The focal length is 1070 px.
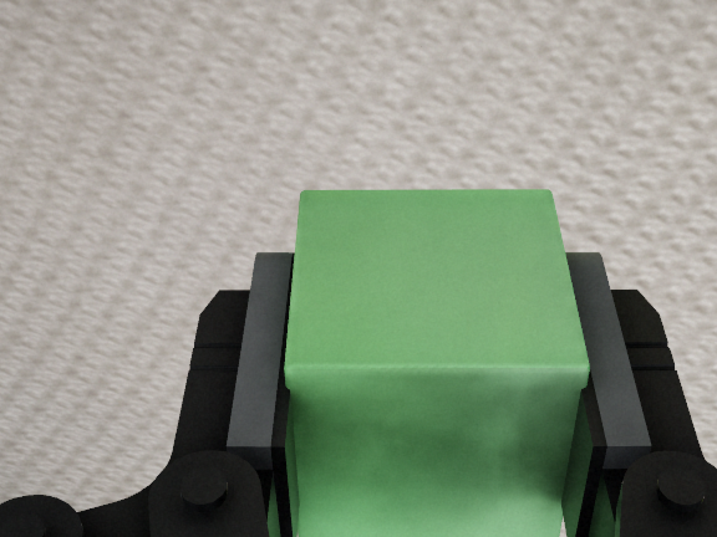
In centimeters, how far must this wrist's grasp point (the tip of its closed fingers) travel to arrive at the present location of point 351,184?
16.9

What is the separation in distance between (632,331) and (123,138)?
0.668 ft

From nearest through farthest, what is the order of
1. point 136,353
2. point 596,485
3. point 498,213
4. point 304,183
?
point 596,485, point 498,213, point 304,183, point 136,353

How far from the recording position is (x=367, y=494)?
0.139 meters

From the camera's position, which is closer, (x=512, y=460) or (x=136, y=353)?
(x=512, y=460)

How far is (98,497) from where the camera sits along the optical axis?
415mm

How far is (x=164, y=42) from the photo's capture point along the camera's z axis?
0.288 m

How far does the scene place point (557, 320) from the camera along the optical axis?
0.427ft

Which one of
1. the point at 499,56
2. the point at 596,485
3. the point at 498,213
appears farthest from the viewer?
the point at 499,56

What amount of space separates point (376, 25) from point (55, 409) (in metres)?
0.191

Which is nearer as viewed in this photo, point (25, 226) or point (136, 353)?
point (25, 226)

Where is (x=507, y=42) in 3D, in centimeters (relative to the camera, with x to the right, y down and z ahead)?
(4.0, -6.0, 28.3)

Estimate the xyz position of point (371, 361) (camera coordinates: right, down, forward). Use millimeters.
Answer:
(2, 11, 125)

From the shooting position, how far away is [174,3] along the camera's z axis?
0.920 ft

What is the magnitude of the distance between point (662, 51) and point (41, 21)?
6.53 inches

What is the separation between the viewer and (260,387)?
5.01 inches

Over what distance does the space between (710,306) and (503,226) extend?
217mm

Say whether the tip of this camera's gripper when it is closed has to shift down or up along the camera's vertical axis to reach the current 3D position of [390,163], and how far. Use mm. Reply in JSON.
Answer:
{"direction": "up", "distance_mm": 39}

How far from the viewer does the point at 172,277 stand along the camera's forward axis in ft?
1.120

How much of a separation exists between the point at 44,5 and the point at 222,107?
54 millimetres

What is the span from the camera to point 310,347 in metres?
0.127

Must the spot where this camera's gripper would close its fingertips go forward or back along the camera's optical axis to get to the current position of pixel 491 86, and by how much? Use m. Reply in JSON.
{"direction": "forward", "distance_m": 0.142}

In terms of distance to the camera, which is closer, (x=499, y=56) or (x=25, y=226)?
(x=499, y=56)

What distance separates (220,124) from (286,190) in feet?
0.094

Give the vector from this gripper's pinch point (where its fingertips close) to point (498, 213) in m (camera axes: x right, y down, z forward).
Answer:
(0.010, -0.016, -0.004)

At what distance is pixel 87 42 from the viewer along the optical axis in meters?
0.289

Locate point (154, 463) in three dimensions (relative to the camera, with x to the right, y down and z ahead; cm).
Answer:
(-7.6, 7.3, 40.1)
